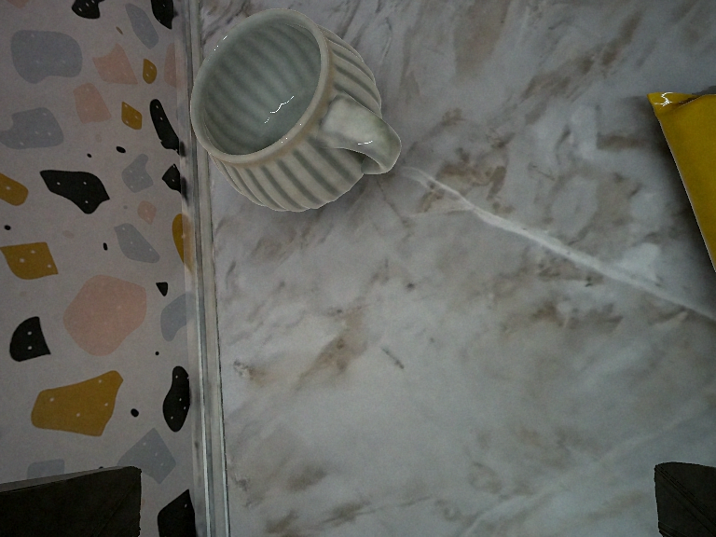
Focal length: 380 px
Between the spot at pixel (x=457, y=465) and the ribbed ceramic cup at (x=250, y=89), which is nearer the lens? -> The spot at pixel (x=457, y=465)
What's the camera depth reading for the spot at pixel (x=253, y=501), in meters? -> Approximately 0.235 m
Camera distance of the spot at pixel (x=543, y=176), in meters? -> Approximately 0.202 m
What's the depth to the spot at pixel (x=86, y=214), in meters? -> Approximately 0.275 m
